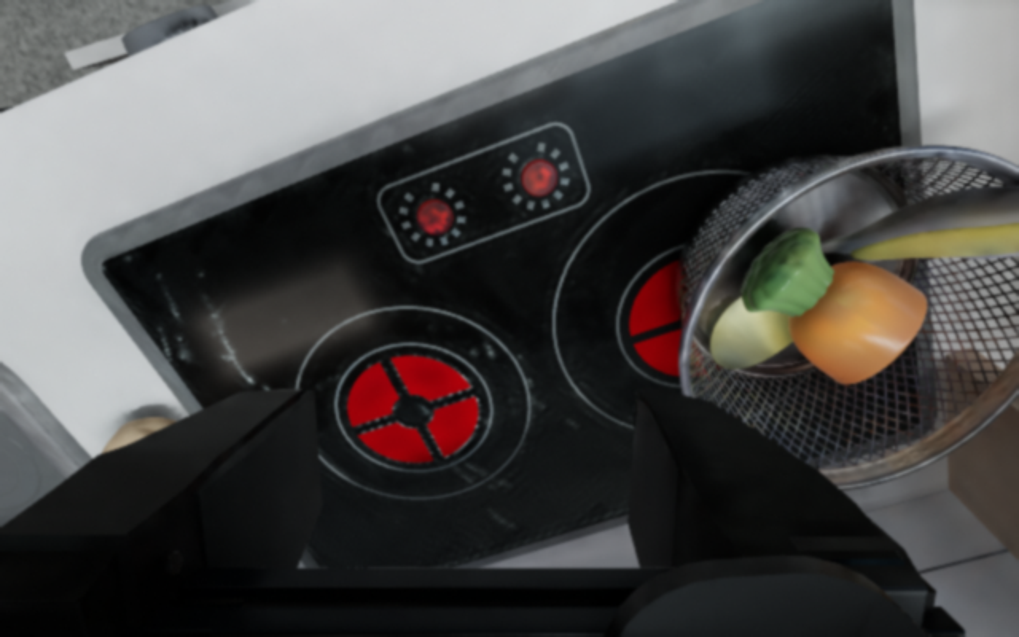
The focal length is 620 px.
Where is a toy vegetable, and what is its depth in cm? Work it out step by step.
Pixel: (825, 300)
Edge pixels: (799, 350), (858, 262)
Apparent size = √((858 − 799)² + (350 − 262)²) = 106 px
Real size ≈ 3.2 cm
Depth = focal length × real size ÷ apparent size = 620 × 3.2 ÷ 106 = 18.7 cm
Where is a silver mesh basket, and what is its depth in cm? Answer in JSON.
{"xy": [715, 265], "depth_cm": 16.1}
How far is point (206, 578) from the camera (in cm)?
6.6
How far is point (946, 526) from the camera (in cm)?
26.4
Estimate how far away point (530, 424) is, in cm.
24.7
